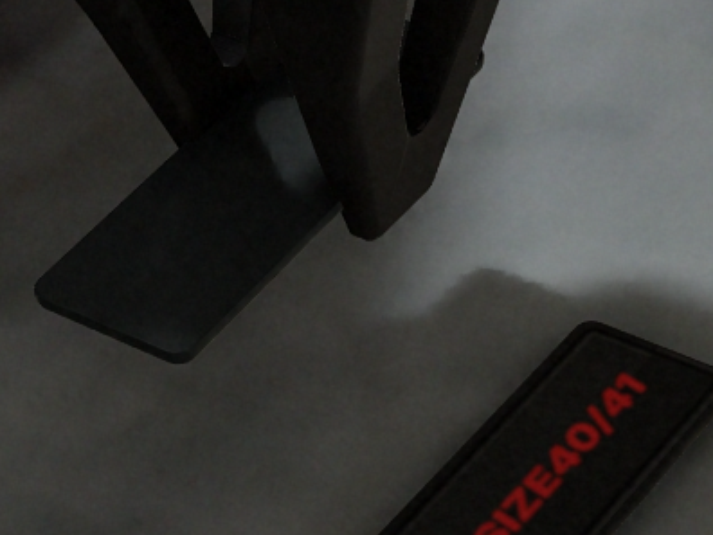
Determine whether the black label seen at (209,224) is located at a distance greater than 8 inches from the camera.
yes

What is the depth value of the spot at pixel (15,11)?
17.5 inches

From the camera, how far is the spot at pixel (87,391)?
14.7 inches

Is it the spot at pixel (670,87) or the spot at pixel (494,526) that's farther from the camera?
the spot at pixel (670,87)

